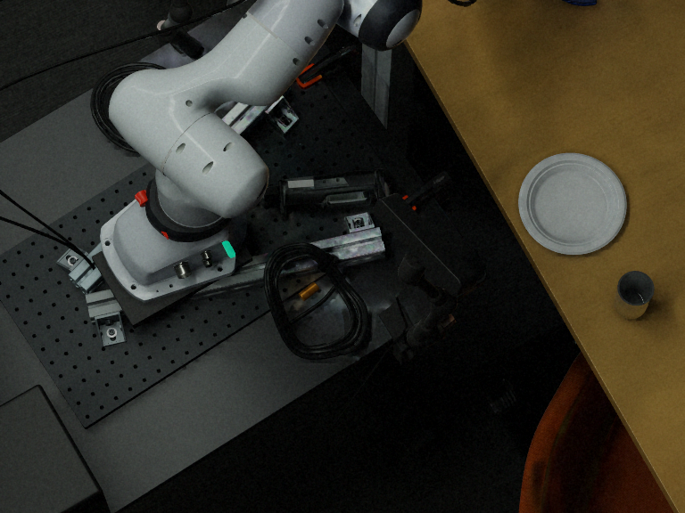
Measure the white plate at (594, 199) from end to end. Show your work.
Real size ≈ 17.5 cm
Endpoints: (518, 203), (627, 203)
Size in pixels = 627 - 518 = 109 px
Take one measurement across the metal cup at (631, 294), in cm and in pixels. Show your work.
Real size ≈ 5.5 cm
Endpoints: (617, 287), (648, 302)
Size in pixels = sqrt((648 - 617)^2 + (302 - 287)^2) = 34 px
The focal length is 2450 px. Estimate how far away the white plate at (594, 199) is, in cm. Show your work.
Depth = focal length * real size / size in pixels = 2450 * 17.5 / 109 = 393.3 cm
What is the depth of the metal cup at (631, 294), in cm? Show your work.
Depth = focal length * real size / size in pixels = 2450 * 5.5 / 34 = 396.3 cm
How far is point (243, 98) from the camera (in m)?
3.369
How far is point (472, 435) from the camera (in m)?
4.618
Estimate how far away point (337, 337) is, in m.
3.730
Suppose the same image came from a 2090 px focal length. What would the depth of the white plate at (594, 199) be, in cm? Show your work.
Depth = focal length * real size / size in pixels = 2090 * 17.5 / 109 = 335.6 cm
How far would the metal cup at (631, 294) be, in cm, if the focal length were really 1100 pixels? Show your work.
Depth = focal length * real size / size in pixels = 1100 * 5.5 / 34 = 177.9 cm
